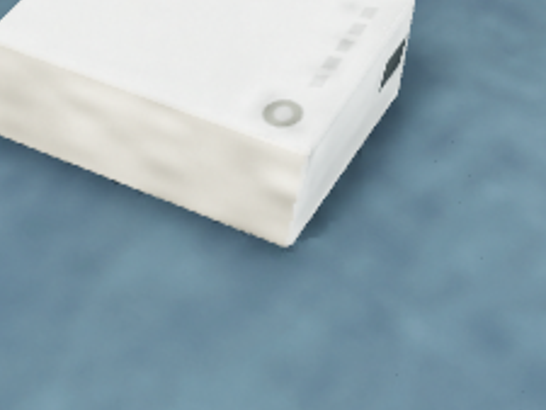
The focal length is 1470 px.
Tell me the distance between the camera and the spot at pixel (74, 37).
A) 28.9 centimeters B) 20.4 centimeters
A
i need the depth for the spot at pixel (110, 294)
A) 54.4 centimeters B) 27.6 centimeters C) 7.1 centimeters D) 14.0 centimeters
B
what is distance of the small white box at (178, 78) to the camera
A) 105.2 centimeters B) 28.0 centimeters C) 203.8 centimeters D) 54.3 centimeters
B
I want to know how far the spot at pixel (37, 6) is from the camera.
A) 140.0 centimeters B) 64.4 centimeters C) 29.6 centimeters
C
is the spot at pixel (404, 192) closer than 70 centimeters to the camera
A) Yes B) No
A
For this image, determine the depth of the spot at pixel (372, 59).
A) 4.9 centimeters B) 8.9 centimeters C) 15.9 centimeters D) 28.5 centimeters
D
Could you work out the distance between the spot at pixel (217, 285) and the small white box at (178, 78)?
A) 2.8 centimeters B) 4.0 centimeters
B
